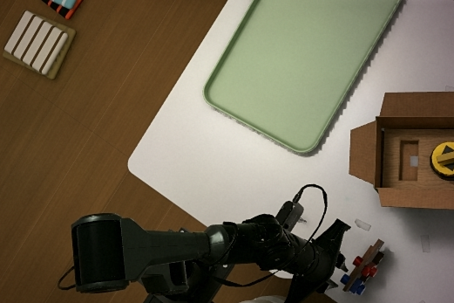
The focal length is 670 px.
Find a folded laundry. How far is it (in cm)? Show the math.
Location: (50, 44)
Endpoints: (27, 68), (49, 19)
Size in pixels = √((49 - 27)² + (68 - 19)²) = 54 px
True size ≈ 19.8 cm
Depth = focal length × true size / size in pixels = 670 × 19.8 / 54 = 245.7 cm
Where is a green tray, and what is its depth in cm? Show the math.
Location: (294, 82)
Endpoints: (243, 17), (354, 80)
Size in pixels = √((354 - 243)² + (80 - 17)²) = 128 px
True size ≈ 26.1 cm
Depth = focal length × true size / size in pixels = 670 × 26.1 / 128 = 136.6 cm
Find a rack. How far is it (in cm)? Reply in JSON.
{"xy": [372, 252], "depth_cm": 112.3}
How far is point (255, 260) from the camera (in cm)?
94.4
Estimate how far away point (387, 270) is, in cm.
117.8
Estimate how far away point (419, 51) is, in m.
1.22
